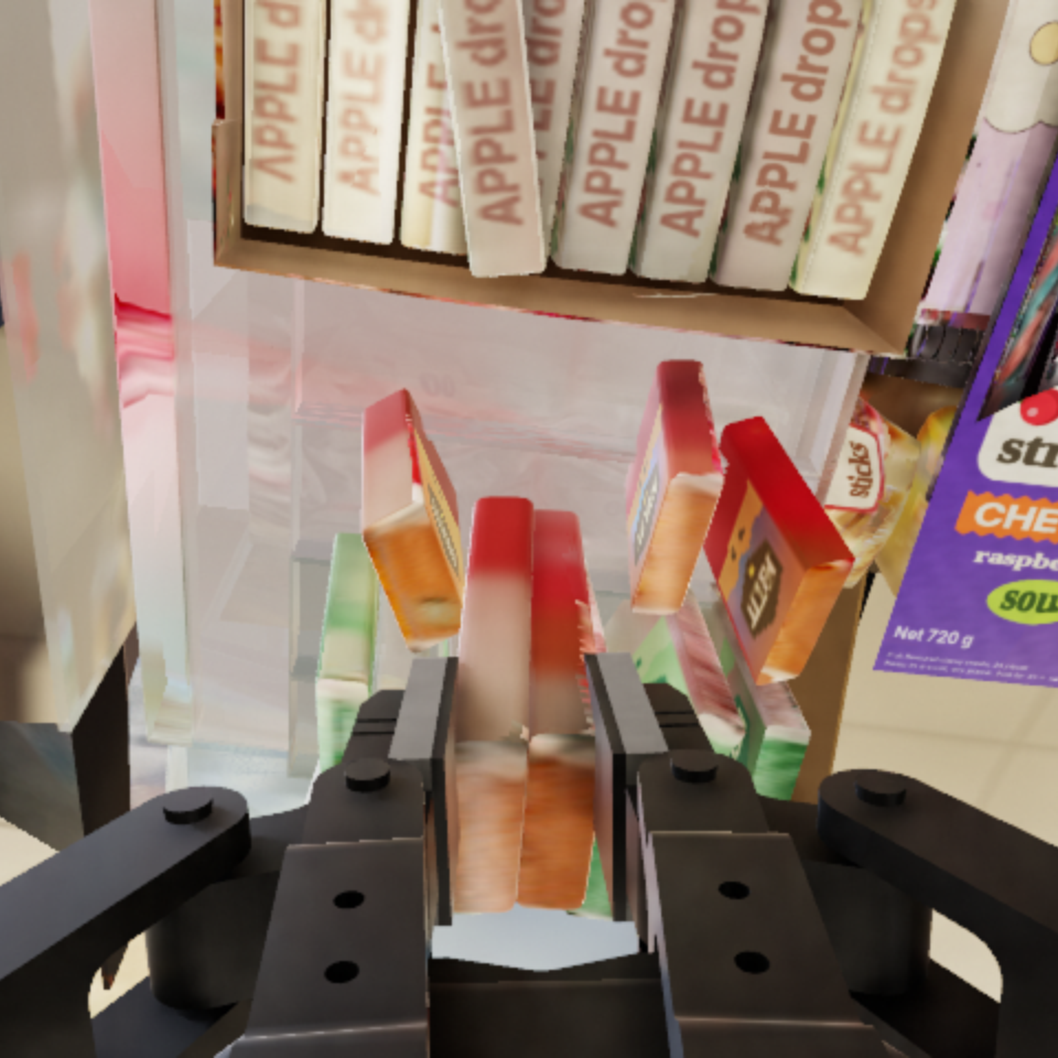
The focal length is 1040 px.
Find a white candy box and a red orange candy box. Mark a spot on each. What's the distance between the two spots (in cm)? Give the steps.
White candy box: at (287, 109), depth ≈ 22.8 cm
Red orange candy box: at (415, 474), depth ≈ 22.8 cm
Gap in the image plane ≈ 8.5 cm
Depth gap = 22.8 − 22.8 = 0.0 cm
Distance = √(gap in the image plane² + depth gap²) = √(8.5² + 0.0²) = 8.5 cm
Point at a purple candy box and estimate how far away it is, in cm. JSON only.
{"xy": [1048, 534], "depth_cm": 62.5}
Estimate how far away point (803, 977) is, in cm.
7.2
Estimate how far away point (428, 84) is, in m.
0.225
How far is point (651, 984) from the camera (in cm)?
8.2
